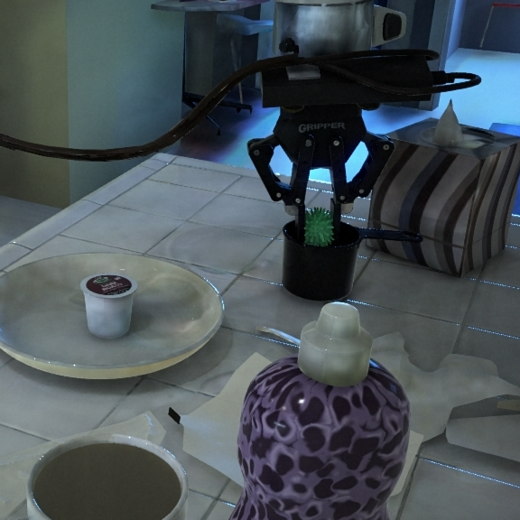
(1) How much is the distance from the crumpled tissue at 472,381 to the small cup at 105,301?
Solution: Best guess: 300 millimeters.
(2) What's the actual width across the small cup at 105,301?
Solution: Looks like 40 millimeters.
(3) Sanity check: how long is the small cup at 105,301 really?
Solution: Looks like 60 millimeters.
